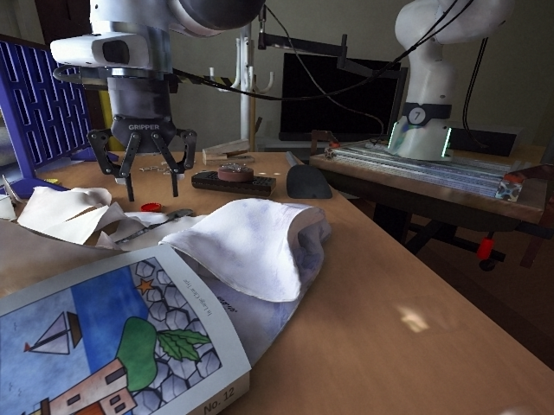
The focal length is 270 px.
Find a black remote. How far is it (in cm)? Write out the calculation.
Location: (202, 178)
Edges: (191, 178), (275, 188)
Size in the image = √((275 - 191)² + (188 - 178)²) = 85 px
Real size ≈ 16.3 cm
Distance = focal length · real size / size in the image = 270 · 16.3 / 85 = 51.8 cm
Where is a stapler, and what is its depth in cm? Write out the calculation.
Location: (238, 146)
Edges: (203, 153), (247, 150)
Size in the image = √((247 - 203)² + (153 - 150)²) = 44 px
Real size ≈ 11.9 cm
Distance = focal length · real size / size in the image = 270 · 11.9 / 44 = 73.0 cm
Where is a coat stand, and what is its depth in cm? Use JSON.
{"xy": [242, 63], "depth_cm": 101.6}
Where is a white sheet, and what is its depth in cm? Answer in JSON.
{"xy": [73, 231], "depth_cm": 30.7}
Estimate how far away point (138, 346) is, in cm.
18.1
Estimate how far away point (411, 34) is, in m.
0.686
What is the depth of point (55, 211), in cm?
37.2
